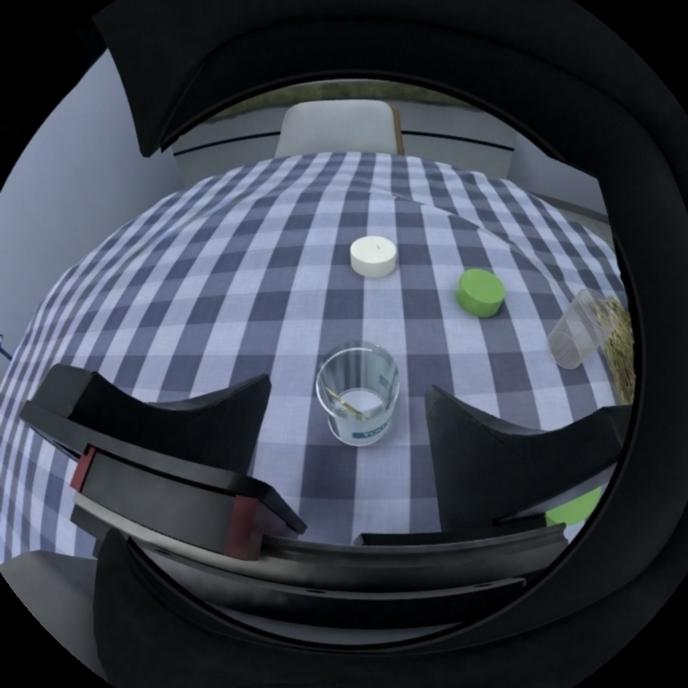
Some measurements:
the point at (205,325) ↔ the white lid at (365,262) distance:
18.1 centimetres
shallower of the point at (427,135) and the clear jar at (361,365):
the clear jar at (361,365)
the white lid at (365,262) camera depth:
28.5 centimetres
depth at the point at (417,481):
18.3 centimetres
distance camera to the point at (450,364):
23.6 centimetres
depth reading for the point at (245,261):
33.2 centimetres
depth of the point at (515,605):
0.8 centimetres
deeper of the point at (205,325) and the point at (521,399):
the point at (205,325)
